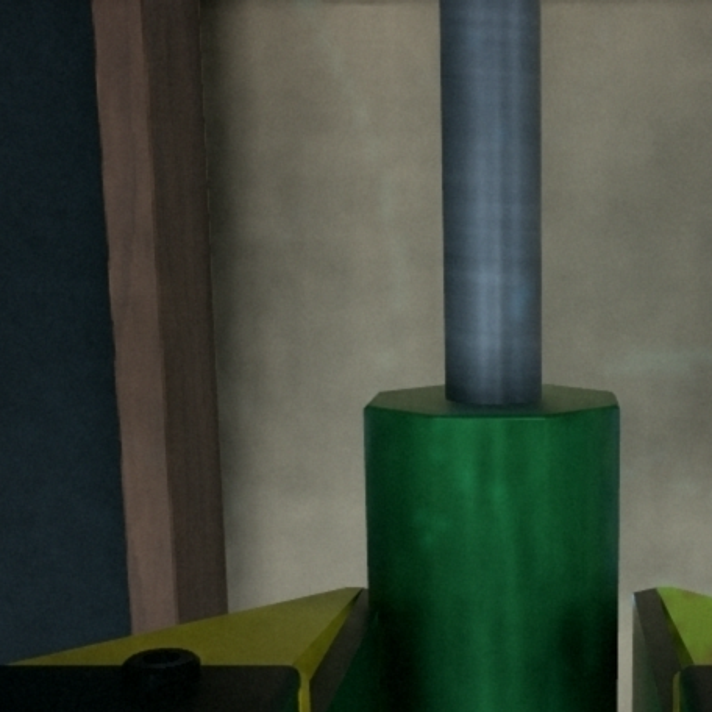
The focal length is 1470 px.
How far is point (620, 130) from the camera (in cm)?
16.2
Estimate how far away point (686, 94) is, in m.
0.161
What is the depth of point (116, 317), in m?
0.145
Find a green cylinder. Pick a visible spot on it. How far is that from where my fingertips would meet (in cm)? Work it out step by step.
Where the fingertips would meet: pixel (500, 706), depth ≈ 11.8 cm
Green cylinder: pixel (541, 634), depth ≈ 10.1 cm
Ahead = object depth - fingertip depth = 10.1 - 11.8 = -1.7 cm
Right of the fingertips ≈ 0.3 cm
Down from the fingertips ≈ -0.7 cm
Straight-line distance = √(ahead² + right² + down²) = √((-1.7)² + 0.3² + (-0.7)²) = 1.9 cm
